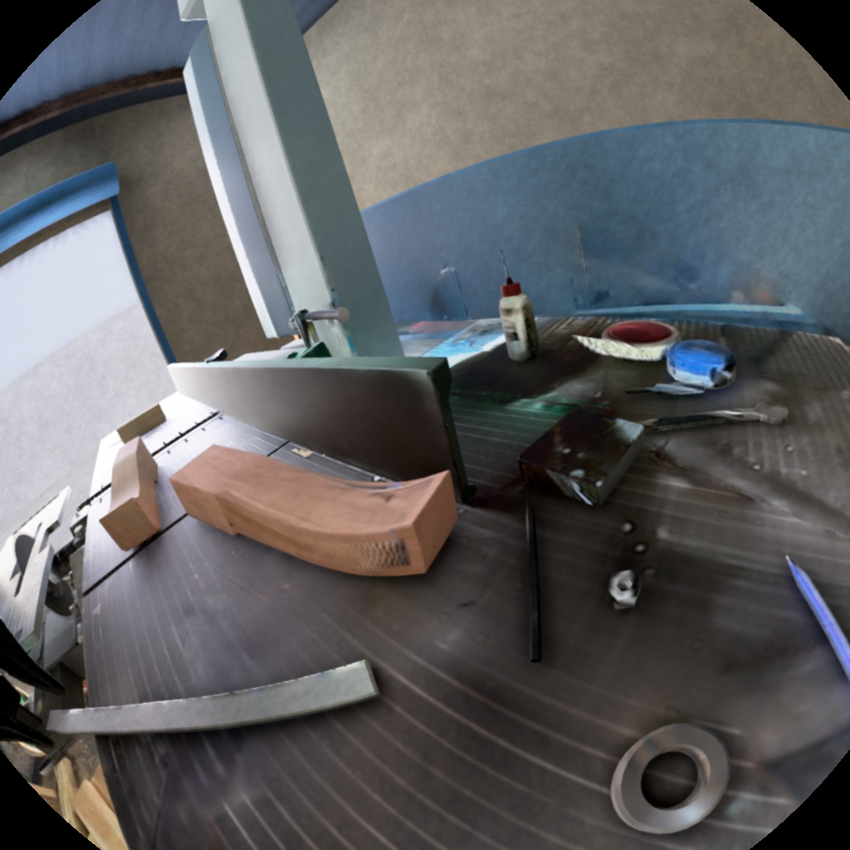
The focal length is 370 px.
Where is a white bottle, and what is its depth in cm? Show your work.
Pixel: (520, 334)
Opposite edges: (503, 331), (536, 324)
Size in pixels = sqrt((536 - 503)^2 + (331 - 324)^2) = 34 px
Physical size: about 3.9 cm
Distance = focal length * physical size / size in pixels = 370 * 3.9 / 34 = 42.4 cm
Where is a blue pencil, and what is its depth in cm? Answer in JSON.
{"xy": [807, 583], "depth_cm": 9.3}
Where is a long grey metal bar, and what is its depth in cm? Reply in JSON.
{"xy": [276, 696], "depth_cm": 13.5}
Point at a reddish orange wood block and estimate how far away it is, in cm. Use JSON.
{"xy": [403, 525], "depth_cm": 17.2}
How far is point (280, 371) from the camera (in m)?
0.33
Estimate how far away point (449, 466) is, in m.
0.23
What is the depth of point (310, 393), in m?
0.31
